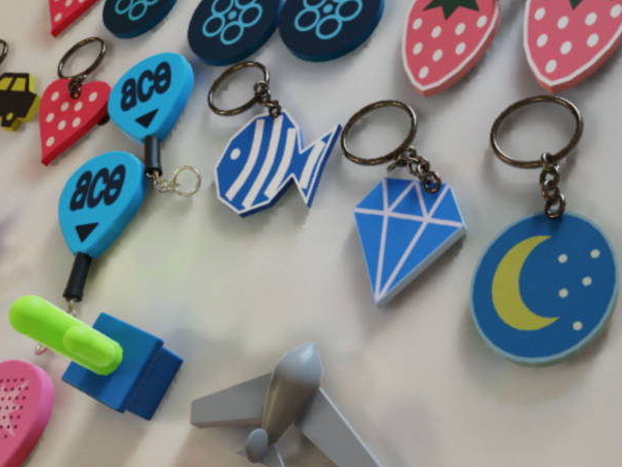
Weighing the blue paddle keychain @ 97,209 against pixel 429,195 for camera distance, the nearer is pixel 429,195.
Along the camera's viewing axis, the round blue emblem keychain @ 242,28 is 33.2 cm out.
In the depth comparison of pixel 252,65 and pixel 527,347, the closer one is pixel 527,347.
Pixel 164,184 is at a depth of 30.5 cm.
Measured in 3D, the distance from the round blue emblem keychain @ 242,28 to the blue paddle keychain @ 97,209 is 10.3 cm.
